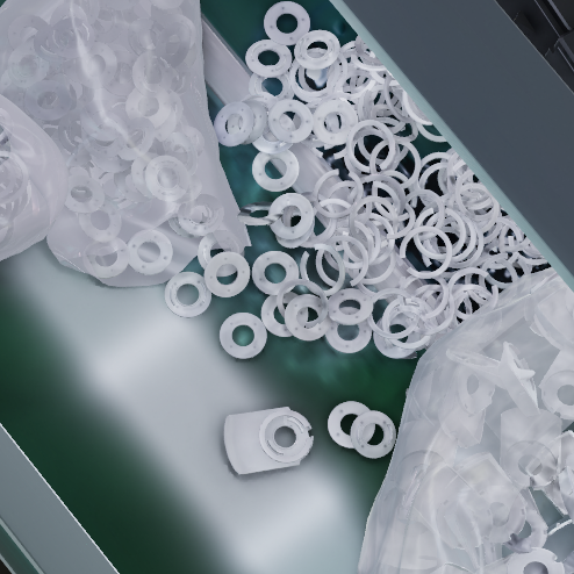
<question>Report the depth value at the flanged disc located at (176, 306). Roughly is fine.</question>
<answer>approx. 10 feet</answer>
<question>Now determine: the white housing located at (251, 461) or point (531, 163), which is farther from the camera?</question>
<answer>the white housing located at (251, 461)</answer>
<question>Is the gap between the camera and point (410, 173) smaller than 16 feet?</question>
<answer>yes</answer>
<question>checking depth order, point (334, 134) or point (565, 228) nearer the camera?</question>
<answer>point (565, 228)</answer>
<question>The flanged disc located at (176, 306) and point (565, 228): distance? Roughly is fine.</question>
<answer>approx. 4 feet</answer>
<question>distance from camera to point (289, 112)? Roughly is fine.</question>
<answer>approx. 10 feet</answer>
<question>Give me the range from the camera to point (285, 236). Roughly is fine.</question>
<answer>approx. 10 feet</answer>
